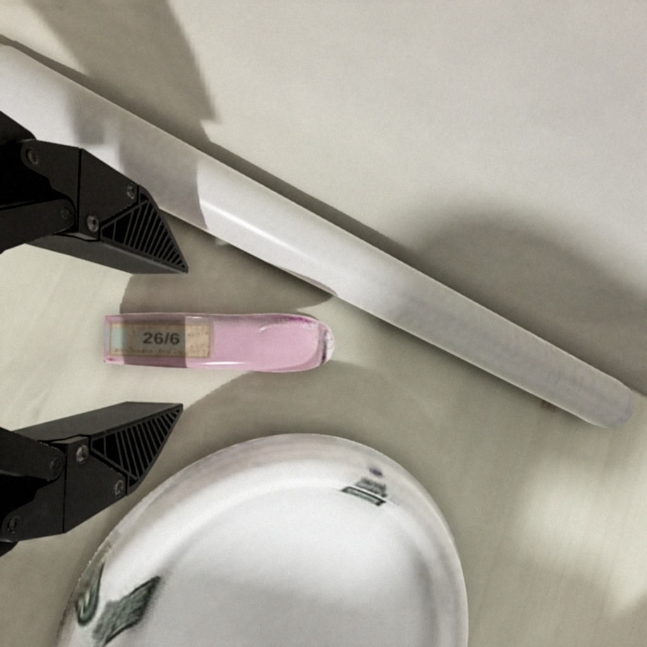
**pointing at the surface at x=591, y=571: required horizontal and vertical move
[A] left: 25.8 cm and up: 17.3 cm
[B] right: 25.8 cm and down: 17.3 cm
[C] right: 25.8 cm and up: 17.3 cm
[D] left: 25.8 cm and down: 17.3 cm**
B

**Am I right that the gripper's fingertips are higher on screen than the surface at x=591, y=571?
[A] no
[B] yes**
B

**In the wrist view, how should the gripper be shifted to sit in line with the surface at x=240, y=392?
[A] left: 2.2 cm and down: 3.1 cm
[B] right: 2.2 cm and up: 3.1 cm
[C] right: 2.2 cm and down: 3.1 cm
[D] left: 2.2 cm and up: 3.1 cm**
C

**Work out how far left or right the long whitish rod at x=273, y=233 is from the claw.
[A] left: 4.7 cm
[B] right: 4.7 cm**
B

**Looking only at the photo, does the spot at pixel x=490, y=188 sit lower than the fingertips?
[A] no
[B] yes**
A

